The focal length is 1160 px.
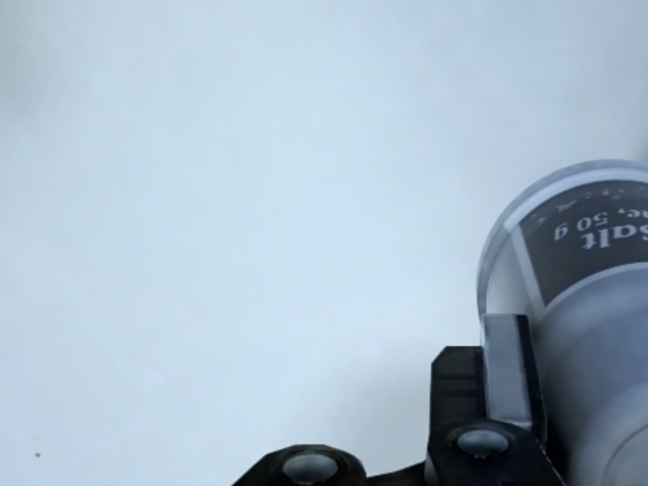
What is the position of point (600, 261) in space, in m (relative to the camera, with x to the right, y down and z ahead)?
(0.039, 0.003, 0.160)

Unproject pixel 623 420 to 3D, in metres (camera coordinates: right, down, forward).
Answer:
(0.036, 0.021, 0.135)

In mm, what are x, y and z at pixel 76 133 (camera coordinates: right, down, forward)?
(-64, -28, 311)

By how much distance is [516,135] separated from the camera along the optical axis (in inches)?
11.88

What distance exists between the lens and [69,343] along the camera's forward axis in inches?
13.07

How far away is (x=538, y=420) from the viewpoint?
0.426 feet

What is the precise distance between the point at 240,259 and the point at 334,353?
0.04m

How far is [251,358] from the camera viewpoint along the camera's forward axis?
329 millimetres

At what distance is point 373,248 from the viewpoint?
12.41 inches

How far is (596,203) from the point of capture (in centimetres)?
18.0

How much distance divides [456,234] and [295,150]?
0.05 metres

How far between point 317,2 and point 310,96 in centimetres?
2.4

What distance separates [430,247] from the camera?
31.4 centimetres

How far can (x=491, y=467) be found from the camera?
0.381 ft

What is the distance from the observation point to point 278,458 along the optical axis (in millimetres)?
120

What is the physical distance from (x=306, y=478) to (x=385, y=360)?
0.694 ft
